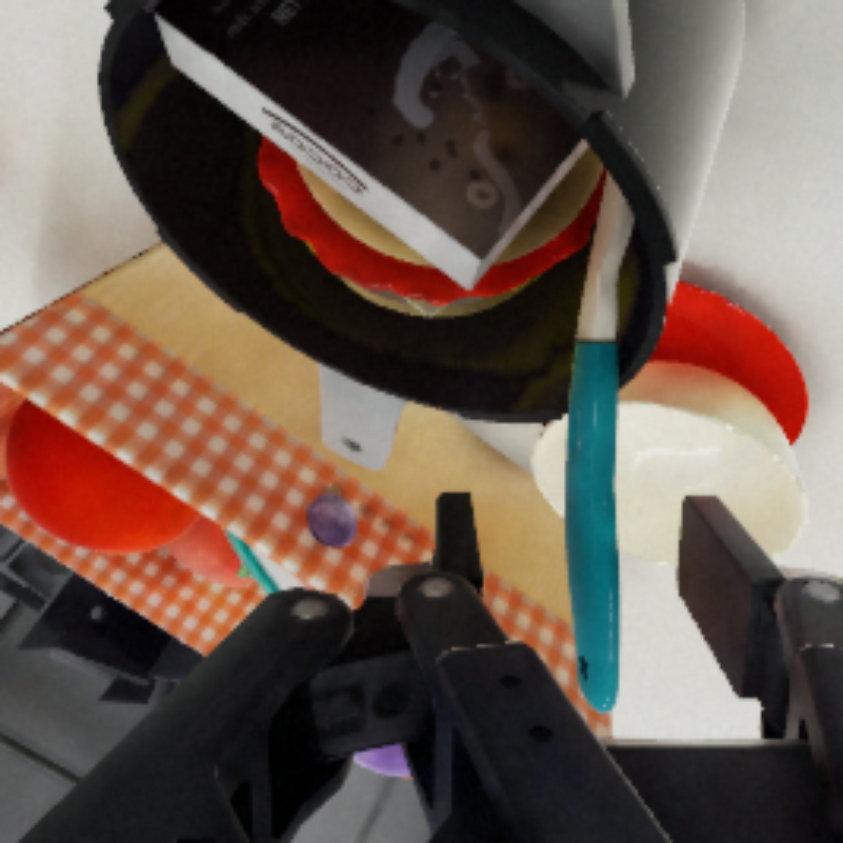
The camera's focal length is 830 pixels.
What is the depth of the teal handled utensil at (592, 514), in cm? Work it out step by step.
Actual span ≈ 7.0 cm
Endpoints: (590, 344), (595, 710)
Span in pixels = √((595 - 590)² + (710 - 344)²) = 366 px
Depth = focal length × actual span / span in pixels = 830 × 7.0 / 366 = 15.9 cm
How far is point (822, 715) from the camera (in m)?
0.090
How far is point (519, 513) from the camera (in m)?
0.337
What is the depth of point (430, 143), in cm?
14.2
